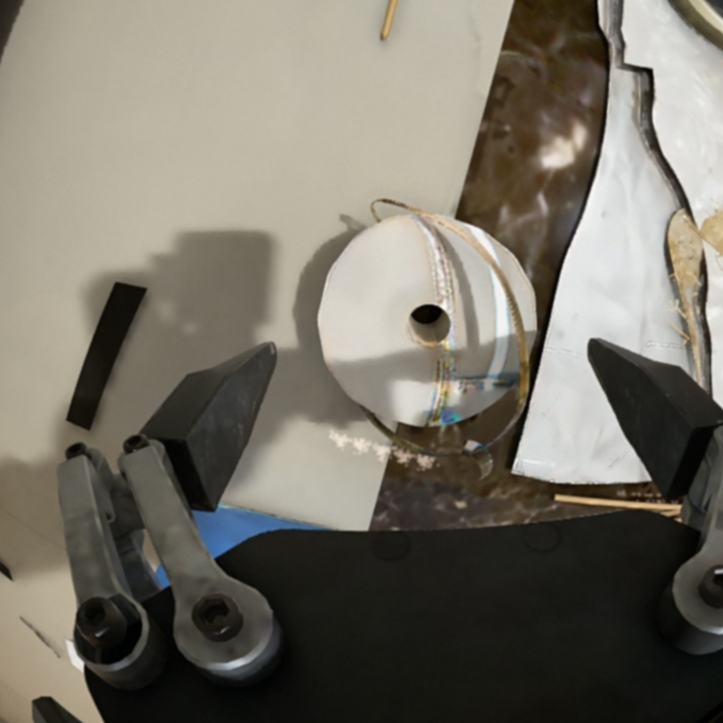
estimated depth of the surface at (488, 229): 176 millimeters
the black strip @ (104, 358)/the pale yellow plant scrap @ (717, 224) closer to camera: the pale yellow plant scrap
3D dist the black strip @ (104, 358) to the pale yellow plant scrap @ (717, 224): 331 millimeters
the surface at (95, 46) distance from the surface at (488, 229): 249 millimeters
